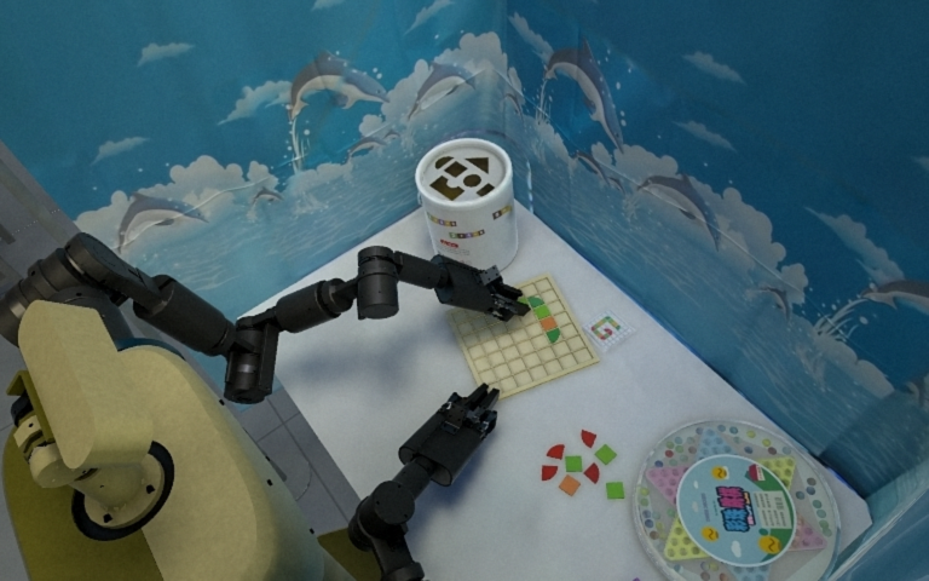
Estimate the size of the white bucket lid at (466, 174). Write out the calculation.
Real span ≈ 18.1 cm
Opposite edges: (415, 174), (512, 174)
Apparent span = 512 - 415 = 97 px
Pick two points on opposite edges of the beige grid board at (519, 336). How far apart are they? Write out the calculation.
Real span ≈ 22.1 cm
Opposite edges: (465, 358), (574, 316)
Apparent span = √((574 - 465)² + (358 - 316)²) = 117 px
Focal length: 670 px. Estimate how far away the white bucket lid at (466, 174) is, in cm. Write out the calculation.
Distance from the camera = focal length × real span / apparent span = 670 × 18.1 / 97 = 125.0 cm
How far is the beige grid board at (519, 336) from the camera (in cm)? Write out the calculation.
Distance from the camera = focal length × real span / apparent span = 670 × 22.1 / 117 = 126.6 cm
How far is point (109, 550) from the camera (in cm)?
56.0
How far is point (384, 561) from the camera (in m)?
0.87
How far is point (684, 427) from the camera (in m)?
1.10
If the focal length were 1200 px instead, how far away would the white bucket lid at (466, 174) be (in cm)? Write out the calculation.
Distance from the camera = focal length × real span / apparent span = 1200 × 18.1 / 97 = 223.9 cm
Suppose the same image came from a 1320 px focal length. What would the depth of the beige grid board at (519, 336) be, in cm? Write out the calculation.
Distance from the camera = focal length × real span / apparent span = 1320 × 22.1 / 117 = 249.3 cm
